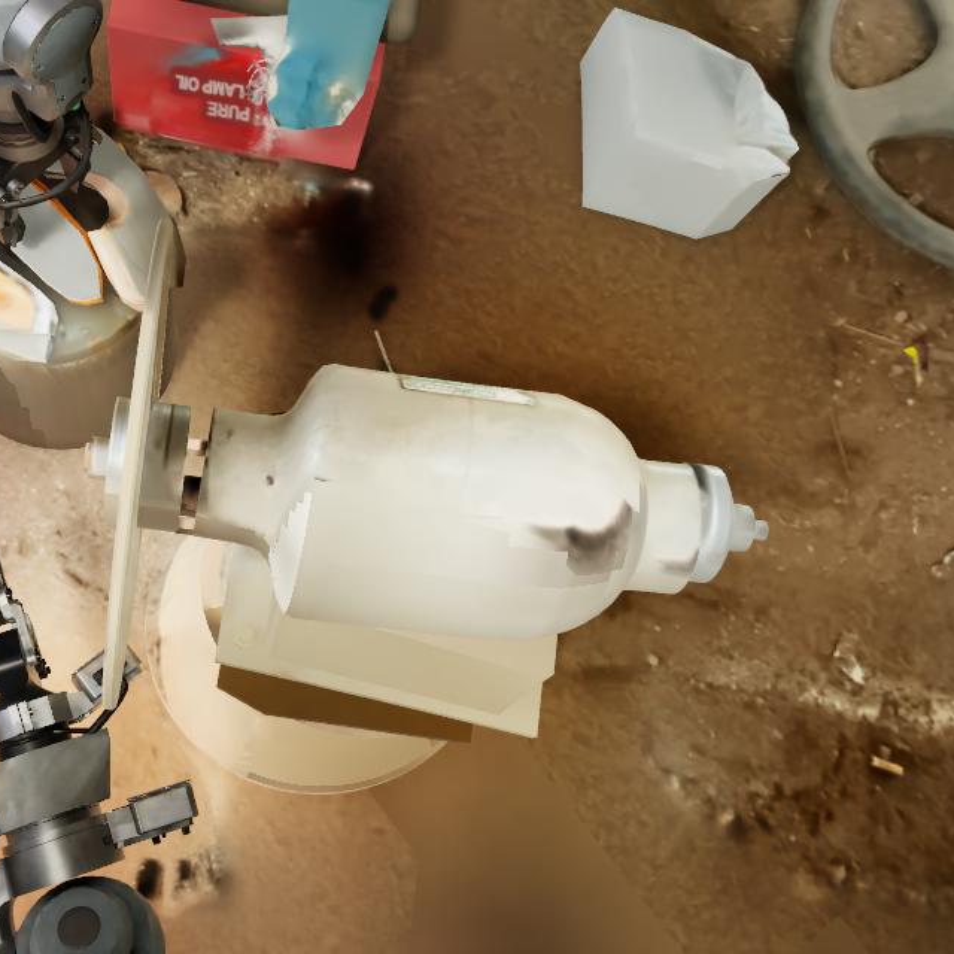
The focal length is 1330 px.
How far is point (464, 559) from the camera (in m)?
0.718
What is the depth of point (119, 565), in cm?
63.2
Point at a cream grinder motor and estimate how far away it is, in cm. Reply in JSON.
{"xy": [419, 506], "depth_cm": 70.9}
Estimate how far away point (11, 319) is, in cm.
101.5
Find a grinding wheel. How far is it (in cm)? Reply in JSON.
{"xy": [145, 476], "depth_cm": 72.4}
